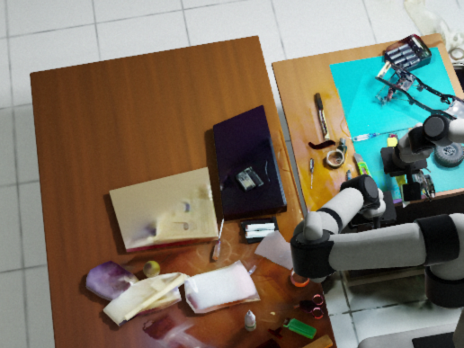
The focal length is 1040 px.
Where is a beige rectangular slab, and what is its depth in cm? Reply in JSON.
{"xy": [192, 215], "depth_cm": 260.0}
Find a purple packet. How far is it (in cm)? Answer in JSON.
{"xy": [108, 276], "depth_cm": 251.9}
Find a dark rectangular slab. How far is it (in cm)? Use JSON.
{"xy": [230, 135], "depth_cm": 270.8}
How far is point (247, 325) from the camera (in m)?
2.415
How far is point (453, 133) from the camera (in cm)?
228.9
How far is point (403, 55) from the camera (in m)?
2.795
